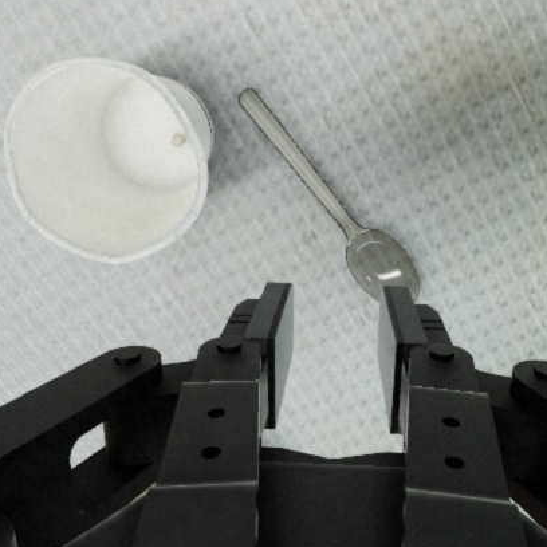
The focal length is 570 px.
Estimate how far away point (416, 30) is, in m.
0.264
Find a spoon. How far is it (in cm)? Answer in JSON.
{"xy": [365, 258], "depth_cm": 29.6}
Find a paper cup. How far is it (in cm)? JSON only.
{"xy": [114, 141], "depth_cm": 28.1}
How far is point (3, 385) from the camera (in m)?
0.332
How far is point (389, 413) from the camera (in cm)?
12.8
